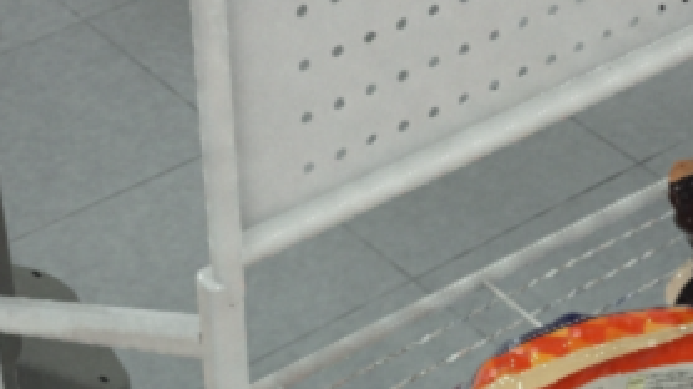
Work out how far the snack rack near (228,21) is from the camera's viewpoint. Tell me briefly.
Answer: 873 mm.
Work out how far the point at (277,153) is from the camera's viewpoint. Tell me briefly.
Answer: 925 mm.
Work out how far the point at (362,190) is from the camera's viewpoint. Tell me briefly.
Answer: 960 mm.
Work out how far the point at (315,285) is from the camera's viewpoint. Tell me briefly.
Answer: 2886 mm.
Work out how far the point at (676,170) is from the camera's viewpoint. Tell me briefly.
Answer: 1256 mm.
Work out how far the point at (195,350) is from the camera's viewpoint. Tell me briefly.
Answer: 971 mm.
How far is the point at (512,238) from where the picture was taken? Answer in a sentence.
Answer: I'd say 2951 mm.
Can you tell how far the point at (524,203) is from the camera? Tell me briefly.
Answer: About 3010 mm.
